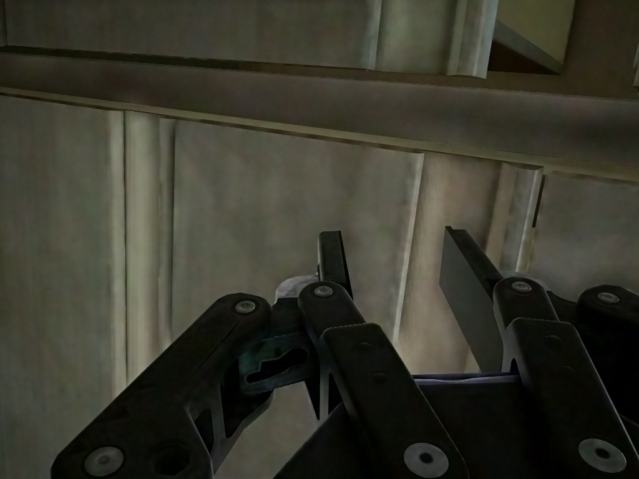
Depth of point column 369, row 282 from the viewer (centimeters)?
19.8 cm
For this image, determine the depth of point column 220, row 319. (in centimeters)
11.4 cm
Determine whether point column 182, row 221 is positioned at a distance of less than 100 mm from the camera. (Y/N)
N
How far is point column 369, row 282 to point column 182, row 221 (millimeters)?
95 mm
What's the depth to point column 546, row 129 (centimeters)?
16.4 cm
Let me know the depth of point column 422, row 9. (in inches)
7.4 in
